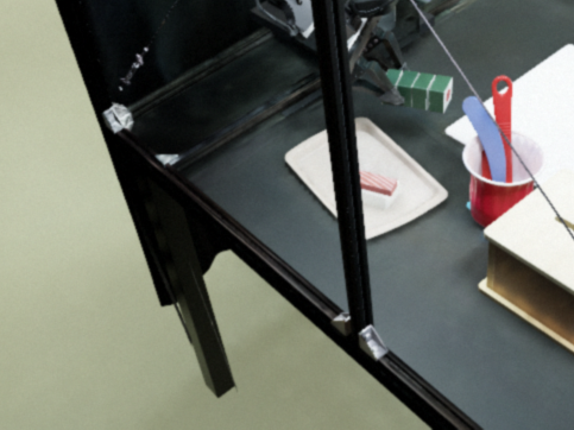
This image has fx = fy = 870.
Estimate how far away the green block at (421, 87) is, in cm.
115.2
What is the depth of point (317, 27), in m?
0.75
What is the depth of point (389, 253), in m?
1.16
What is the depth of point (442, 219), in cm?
118.7
